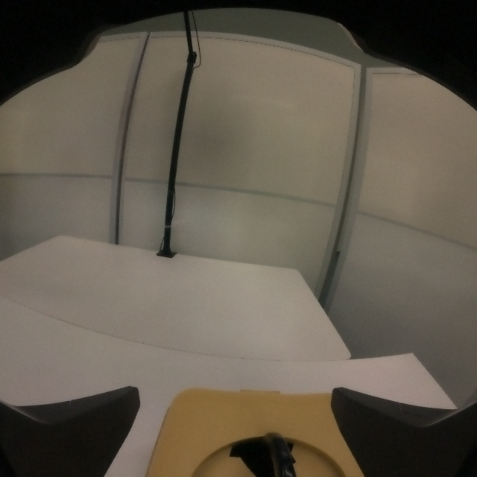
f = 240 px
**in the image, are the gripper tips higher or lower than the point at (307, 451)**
In the image, the gripper tips appear higher than the point at (307, 451).

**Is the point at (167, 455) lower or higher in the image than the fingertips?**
The point at (167, 455) is lower in the image.

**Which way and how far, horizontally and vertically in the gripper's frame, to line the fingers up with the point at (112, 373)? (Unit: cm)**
Move 23.2 cm left and 14.2 cm down.

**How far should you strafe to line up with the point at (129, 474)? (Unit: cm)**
Around 14.2 cm left.

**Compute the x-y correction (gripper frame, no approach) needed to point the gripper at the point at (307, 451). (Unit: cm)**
It's 5.7 cm right and 9.3 cm down in the gripper's frame.

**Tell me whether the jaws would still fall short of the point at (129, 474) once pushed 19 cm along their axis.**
No.

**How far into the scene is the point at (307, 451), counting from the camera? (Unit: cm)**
Roughly 13.4 cm from the viewpoint.

